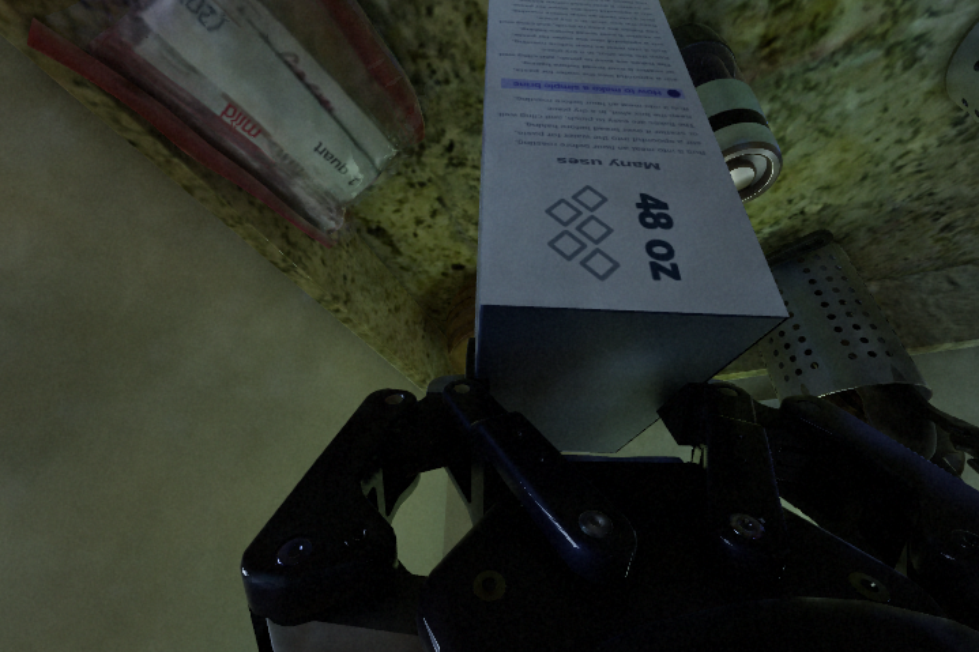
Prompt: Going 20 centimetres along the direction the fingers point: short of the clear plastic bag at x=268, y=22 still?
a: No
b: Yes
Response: a

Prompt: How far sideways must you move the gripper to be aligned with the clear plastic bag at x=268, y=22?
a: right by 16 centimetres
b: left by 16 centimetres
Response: b

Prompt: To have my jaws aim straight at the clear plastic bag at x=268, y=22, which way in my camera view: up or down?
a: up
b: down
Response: a

